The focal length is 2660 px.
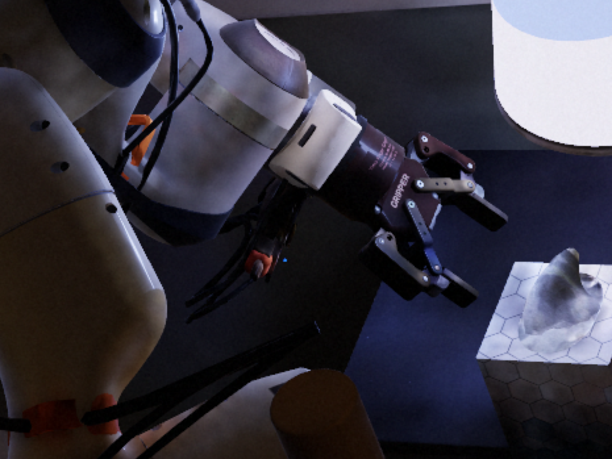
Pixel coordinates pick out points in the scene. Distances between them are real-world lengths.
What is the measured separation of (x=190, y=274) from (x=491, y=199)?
531 mm

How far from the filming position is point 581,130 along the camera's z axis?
2.060 m

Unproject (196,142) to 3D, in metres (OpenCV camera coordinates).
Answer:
(-0.084, -0.067, 2.053)

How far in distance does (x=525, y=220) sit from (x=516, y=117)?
0.298 metres

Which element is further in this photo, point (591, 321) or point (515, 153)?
point (515, 153)

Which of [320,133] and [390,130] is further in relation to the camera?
[390,130]

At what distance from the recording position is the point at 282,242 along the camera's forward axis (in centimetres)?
221.6

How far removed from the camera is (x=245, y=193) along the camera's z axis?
2.753 meters

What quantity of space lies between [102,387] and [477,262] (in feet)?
2.762

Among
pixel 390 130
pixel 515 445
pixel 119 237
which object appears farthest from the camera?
pixel 390 130

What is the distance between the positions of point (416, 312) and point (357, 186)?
21.2 cm

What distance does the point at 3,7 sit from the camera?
1673 millimetres

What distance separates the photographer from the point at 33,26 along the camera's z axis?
1664 mm

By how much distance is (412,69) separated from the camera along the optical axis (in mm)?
2571

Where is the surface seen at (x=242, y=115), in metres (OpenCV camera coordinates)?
(-0.049, -0.088, 2.049)

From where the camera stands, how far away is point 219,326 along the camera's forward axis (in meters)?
2.911

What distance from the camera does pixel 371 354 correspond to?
2.322 meters
